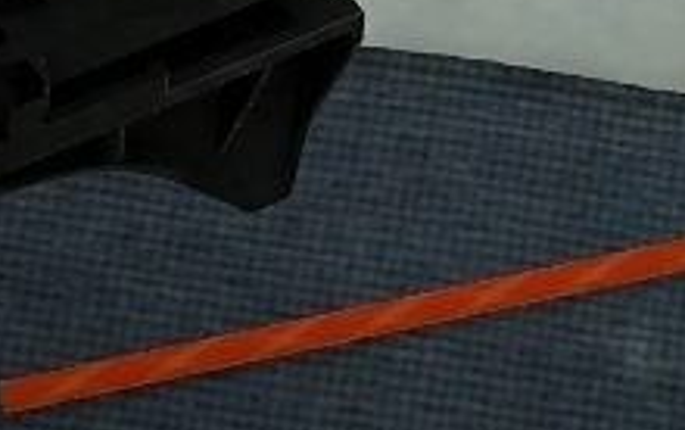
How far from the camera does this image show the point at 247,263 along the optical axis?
1297mm

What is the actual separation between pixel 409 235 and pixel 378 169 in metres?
0.022

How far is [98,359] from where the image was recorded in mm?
1278

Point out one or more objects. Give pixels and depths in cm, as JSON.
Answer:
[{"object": "red straw", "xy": [400, 310], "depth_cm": 128.1}]

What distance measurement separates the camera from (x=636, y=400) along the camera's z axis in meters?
1.278

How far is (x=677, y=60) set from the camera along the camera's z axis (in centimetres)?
134.3

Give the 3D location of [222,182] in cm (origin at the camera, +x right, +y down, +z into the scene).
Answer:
(-2.8, -0.8, 113.3)

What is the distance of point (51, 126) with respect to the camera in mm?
1050

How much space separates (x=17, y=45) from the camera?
104.1 cm

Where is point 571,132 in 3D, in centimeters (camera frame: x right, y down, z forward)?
(6.2, -2.2, 132.5)

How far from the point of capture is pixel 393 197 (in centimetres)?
131.0

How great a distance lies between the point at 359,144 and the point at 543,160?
0.050 m

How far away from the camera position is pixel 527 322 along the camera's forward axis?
1.290 m
